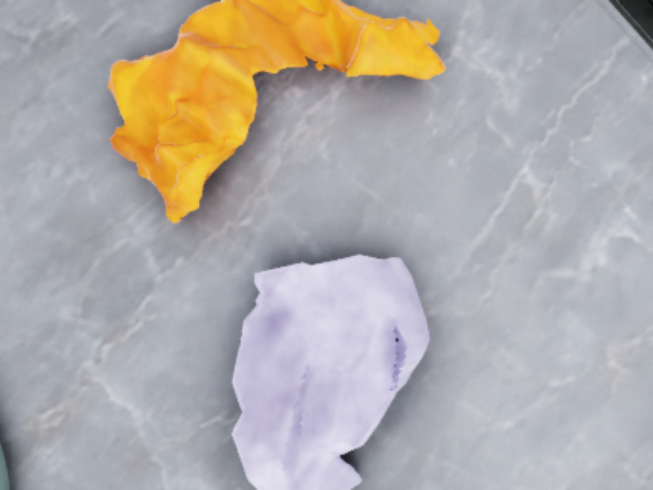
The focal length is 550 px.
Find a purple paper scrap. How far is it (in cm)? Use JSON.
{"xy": [311, 412], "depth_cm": 14.0}
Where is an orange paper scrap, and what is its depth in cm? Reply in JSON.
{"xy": [177, 132], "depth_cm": 15.6}
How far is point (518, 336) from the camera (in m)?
0.159
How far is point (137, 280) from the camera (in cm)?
16.1
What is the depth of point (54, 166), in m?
0.166
